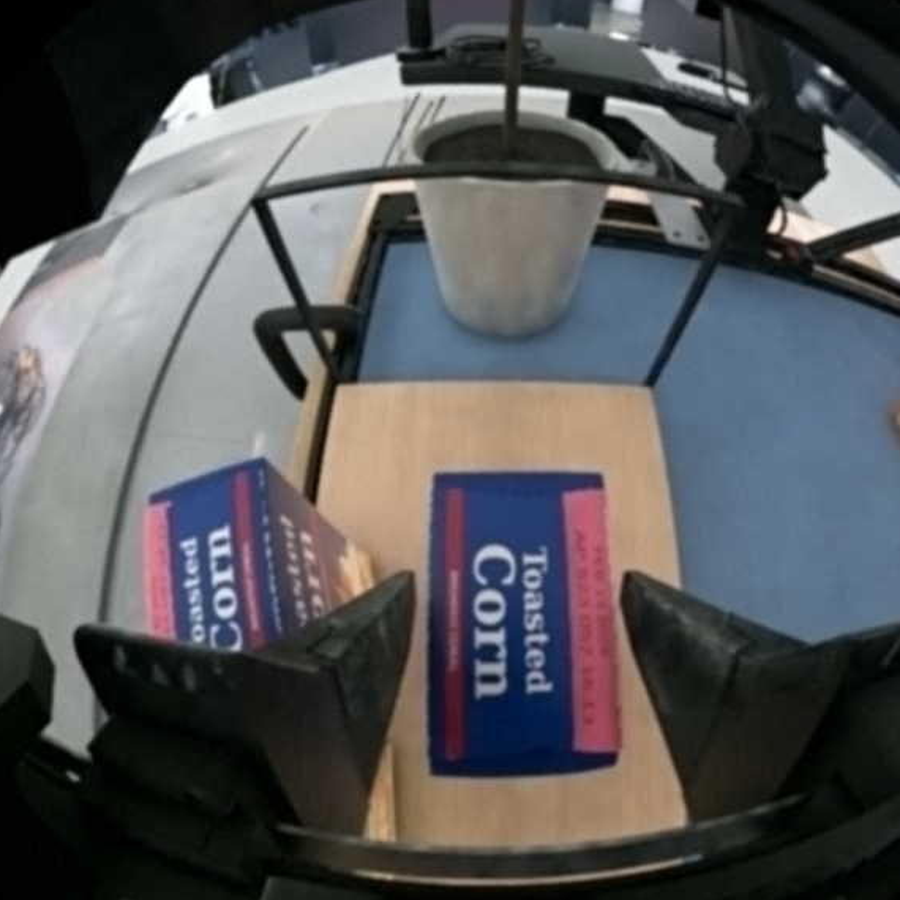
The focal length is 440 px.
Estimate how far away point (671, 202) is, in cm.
38.6
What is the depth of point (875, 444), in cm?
30.7
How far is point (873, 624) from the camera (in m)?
0.249
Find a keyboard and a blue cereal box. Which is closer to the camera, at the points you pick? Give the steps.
Keyboard: pixel (678, 95), depth ≈ 50.4 cm
Blue cereal box: pixel (488, 652), depth ≈ 9.3 cm
Comparison: 9.3 < 50.4
Answer: blue cereal box
